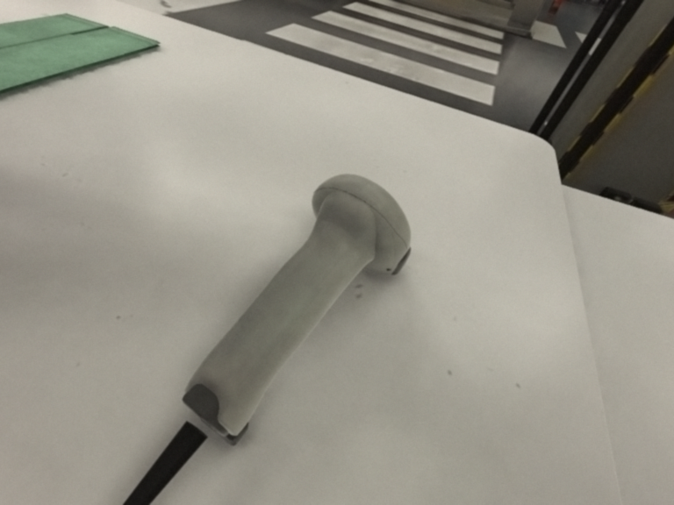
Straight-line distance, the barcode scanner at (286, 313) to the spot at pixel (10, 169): 28.2 cm.
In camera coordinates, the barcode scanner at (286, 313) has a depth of 13.1 cm.
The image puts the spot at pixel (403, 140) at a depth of 36.0 cm.
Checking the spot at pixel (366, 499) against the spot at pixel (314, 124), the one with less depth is the spot at pixel (366, 499).
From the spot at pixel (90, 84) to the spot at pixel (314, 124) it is 25.5 cm.
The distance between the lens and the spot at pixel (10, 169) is 25.3 cm.
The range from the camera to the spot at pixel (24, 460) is 13.9 cm.
